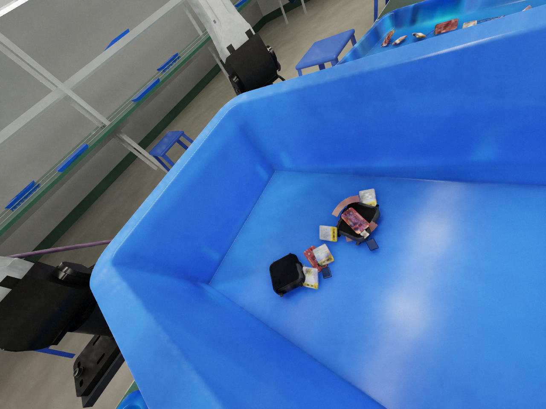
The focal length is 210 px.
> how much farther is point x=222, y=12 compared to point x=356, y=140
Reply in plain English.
The range offset of point x=222, y=12 beyond point x=356, y=140 is 8.2 cm.
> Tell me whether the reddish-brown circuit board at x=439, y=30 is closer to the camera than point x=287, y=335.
no
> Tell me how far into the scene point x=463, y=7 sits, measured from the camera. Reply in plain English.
In this image, the depth of point x=463, y=7 is roughly 35.6 cm.
